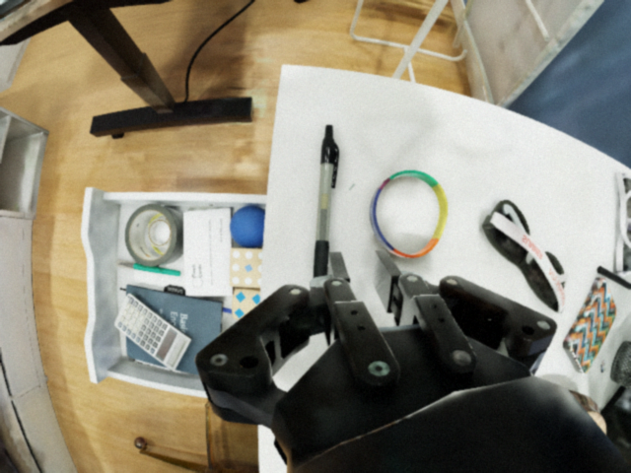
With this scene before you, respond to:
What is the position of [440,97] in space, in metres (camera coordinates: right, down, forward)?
(0.114, -0.128, 0.226)

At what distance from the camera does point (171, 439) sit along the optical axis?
88.9cm

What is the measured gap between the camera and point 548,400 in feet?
0.103

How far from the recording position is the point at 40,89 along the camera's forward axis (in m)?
0.880

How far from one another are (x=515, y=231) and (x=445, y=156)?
88 millimetres

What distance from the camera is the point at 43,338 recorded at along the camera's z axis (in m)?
0.851

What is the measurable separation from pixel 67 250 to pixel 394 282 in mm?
1306

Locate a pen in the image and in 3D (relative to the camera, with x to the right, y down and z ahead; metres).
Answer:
(325, 200), at (0.007, -0.026, 0.204)

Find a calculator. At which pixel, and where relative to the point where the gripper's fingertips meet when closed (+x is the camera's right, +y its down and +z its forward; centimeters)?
[170, 339], offset (-25.7, 14.8, 22.9)

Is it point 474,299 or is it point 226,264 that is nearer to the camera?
point 474,299

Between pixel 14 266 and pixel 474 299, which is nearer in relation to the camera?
pixel 474 299

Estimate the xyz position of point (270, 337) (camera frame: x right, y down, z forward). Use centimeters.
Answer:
(-1.6, 3.6, 9.7)

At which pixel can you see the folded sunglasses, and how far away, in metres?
[504,229], 0.199 metres

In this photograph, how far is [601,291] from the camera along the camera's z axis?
0.221 meters

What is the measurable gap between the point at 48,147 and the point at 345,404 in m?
1.563

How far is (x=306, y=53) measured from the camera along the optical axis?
988mm

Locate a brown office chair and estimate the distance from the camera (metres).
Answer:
[185,464], 0.784 metres

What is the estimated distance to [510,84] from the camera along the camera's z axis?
0.676 meters

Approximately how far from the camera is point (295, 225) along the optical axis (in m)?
0.212

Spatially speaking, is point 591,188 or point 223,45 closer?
point 591,188
